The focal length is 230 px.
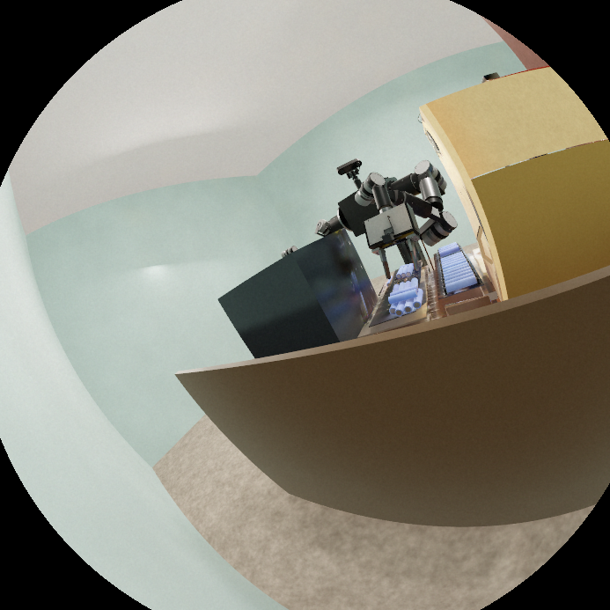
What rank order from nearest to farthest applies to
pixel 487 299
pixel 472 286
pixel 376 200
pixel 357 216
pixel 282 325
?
pixel 487 299, pixel 472 286, pixel 282 325, pixel 376 200, pixel 357 216

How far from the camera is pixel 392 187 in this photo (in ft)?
3.559

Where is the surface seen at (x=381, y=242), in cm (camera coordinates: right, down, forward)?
(19.9, -16.5, 57.7)

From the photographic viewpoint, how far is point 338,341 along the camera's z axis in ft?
1.577

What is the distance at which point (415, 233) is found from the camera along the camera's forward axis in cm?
51.2

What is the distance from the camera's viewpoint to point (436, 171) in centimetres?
87.5

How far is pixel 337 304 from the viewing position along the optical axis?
20.19 inches

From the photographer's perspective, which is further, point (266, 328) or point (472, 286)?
point (266, 328)

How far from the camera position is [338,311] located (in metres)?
0.508

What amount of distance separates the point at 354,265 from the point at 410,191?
72.6 cm

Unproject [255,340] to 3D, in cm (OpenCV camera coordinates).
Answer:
(-13.4, 9.5, 62.1)

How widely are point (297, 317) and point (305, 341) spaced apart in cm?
6.4

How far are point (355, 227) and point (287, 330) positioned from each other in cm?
107.4

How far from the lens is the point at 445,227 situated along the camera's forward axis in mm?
705

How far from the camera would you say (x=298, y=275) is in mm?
455

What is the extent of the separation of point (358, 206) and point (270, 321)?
3.412 feet

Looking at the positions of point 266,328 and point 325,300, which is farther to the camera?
point 266,328
